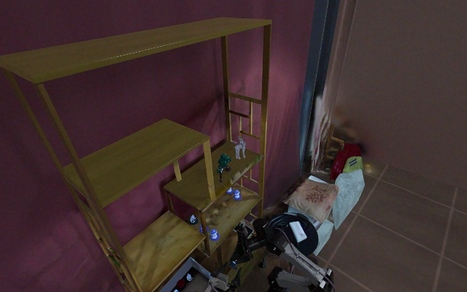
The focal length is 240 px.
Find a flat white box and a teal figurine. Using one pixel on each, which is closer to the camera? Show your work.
Flat white box: at (297, 229), depth ~ 165.3 cm
Teal figurine: at (223, 158), depth ~ 106.6 cm
Comparison: 106.6 < 165.3
Answer: teal figurine
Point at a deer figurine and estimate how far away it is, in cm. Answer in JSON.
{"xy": [237, 151], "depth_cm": 120.0}
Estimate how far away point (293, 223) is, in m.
1.70
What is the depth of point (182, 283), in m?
1.30
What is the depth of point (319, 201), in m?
1.93
